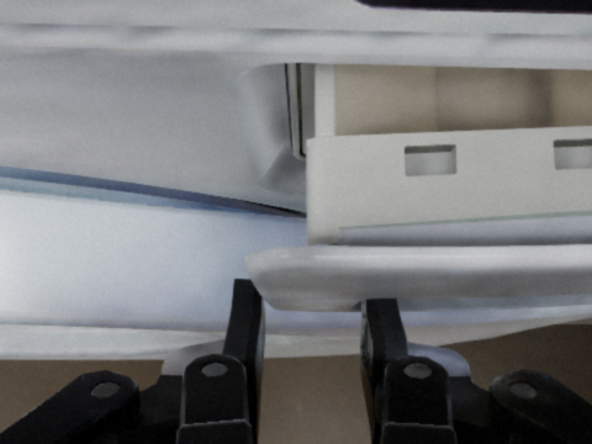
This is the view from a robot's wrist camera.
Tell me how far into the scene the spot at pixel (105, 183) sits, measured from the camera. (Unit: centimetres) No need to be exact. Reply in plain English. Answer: Approximately 26 cm.
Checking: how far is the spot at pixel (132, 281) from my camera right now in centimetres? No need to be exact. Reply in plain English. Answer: Estimated at 23 cm.
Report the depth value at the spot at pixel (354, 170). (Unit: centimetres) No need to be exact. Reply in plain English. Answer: That's 14 cm.
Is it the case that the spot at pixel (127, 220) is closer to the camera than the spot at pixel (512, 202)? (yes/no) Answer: No.
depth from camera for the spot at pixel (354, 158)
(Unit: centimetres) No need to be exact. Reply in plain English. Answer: About 14 cm.
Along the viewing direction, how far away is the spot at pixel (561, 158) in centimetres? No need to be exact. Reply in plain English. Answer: It's about 15 cm away.
